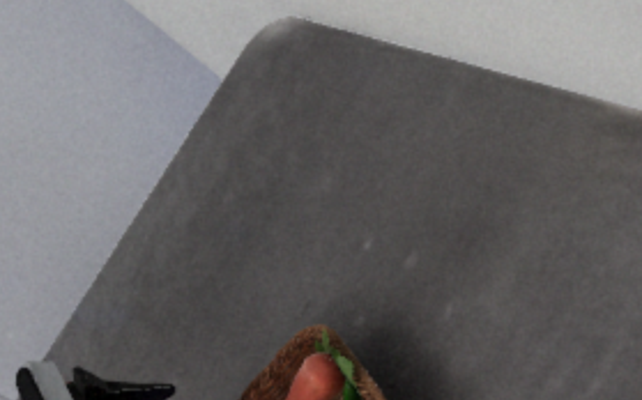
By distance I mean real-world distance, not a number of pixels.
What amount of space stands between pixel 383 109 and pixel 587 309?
386mm

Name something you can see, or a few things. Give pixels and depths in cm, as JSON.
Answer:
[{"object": "red carrot", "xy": [327, 366], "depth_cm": 138.5}]

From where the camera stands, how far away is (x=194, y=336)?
1637 millimetres

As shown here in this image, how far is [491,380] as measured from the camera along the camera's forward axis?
1.342 m

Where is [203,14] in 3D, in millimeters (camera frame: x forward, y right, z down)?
(2124, -149, -236)

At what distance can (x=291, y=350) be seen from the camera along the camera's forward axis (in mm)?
1426

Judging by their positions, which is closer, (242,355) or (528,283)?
(528,283)

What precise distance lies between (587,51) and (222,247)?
0.500 metres

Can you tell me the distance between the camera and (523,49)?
1433mm

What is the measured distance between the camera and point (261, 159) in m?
1.713

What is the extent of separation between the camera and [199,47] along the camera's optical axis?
2351mm

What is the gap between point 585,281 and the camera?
132.8 centimetres

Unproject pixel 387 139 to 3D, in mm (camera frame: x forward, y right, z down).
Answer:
(1591, 64, -59)

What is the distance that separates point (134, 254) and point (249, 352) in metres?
0.265

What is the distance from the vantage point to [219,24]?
2117mm

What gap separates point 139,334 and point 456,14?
0.493 meters
